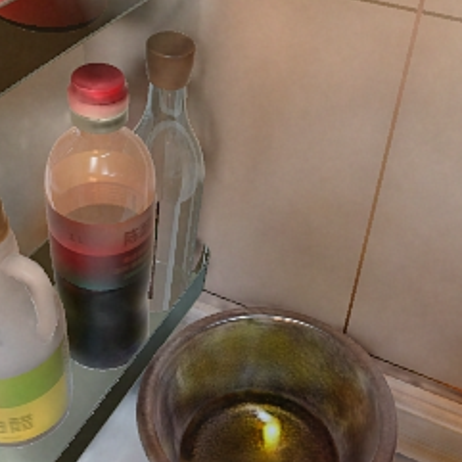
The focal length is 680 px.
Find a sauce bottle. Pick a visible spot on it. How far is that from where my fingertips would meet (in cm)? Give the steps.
Where the fingertips would meet: at (218, 450), depth ≈ 10.6 cm
Sauce bottle: at (92, 179), depth ≈ 41.2 cm
Forward = object depth - fingertip depth = 41.2 - 10.6 = 30.6 cm
Right of the fingertips ≈ -7.1 cm
Down from the fingertips ≈ -6.6 cm
Straight-line distance = √(forward² + right² + down²) = √(30.6² + (-7.1)² + (-6.6)²) = 32.1 cm
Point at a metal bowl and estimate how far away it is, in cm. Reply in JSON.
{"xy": [219, 438], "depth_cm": 59.6}
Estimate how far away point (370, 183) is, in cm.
48.9
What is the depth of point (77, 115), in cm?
39.6
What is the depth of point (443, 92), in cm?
42.5
